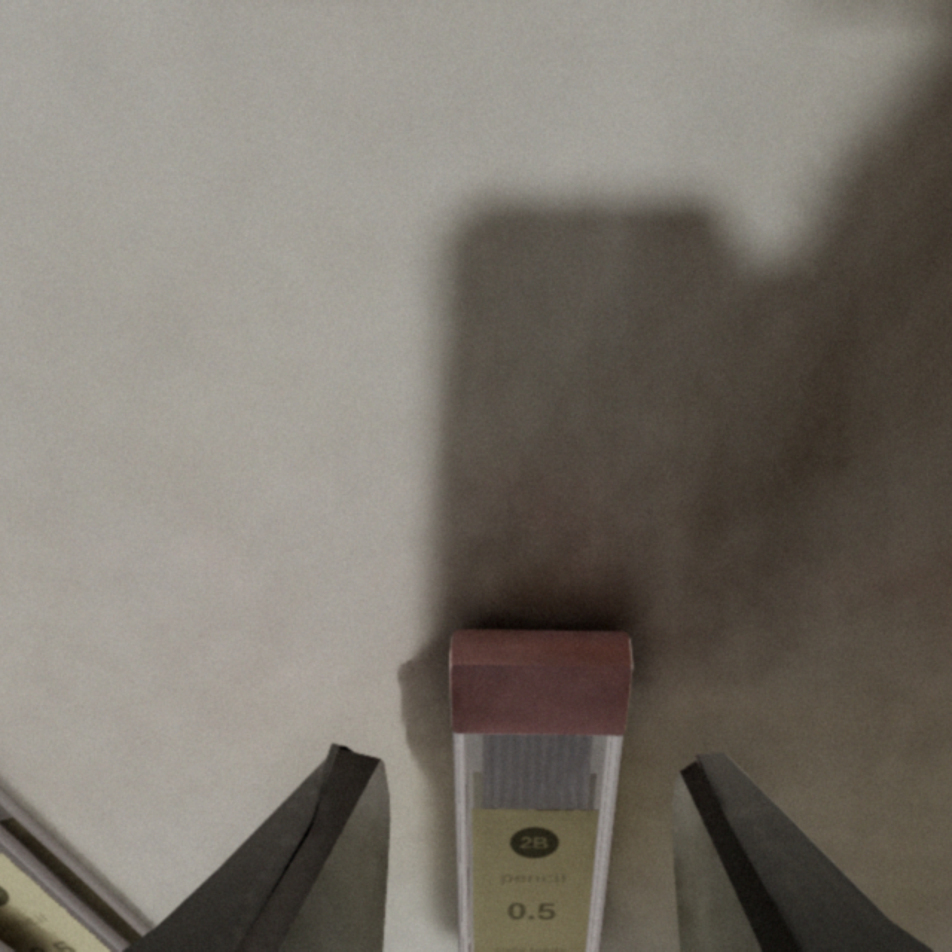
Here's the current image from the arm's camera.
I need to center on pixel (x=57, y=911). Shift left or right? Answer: Left.
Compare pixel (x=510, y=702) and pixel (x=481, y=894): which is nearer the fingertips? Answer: Pixel (x=510, y=702).
